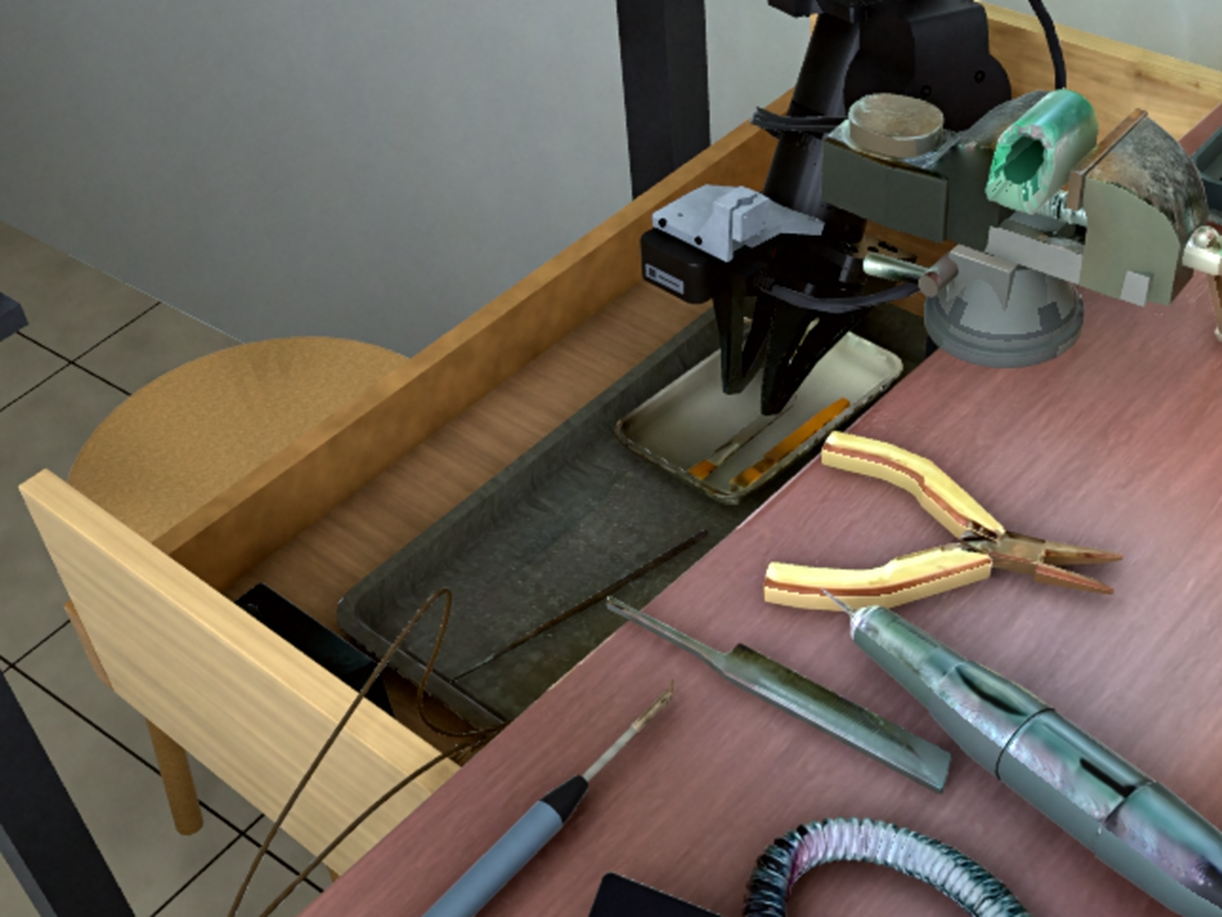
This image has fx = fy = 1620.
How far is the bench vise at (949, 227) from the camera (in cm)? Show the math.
True size ≈ 10.8 cm
Opposite edges: (929, 102), (971, 362)
Size in the image = sqrt((971 - 929)^2 + (362 - 102)^2) = 263 px
Distance = focal length * true size / size in the image = 1620 * 10.8 / 263 = 66.5 cm
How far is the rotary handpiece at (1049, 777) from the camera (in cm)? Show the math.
True size ≈ 2.8 cm
Opposite edges: (1030, 804), (1083, 731)
Size in the image = sqrt((1083 - 1030)^2 + (804 - 731)^2) = 90 px
Distance = focal length * true size / size in the image = 1620 * 2.8 / 90 = 50.4 cm
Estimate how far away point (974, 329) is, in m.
0.673
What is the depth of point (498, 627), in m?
0.827
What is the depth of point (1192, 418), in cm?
64.3
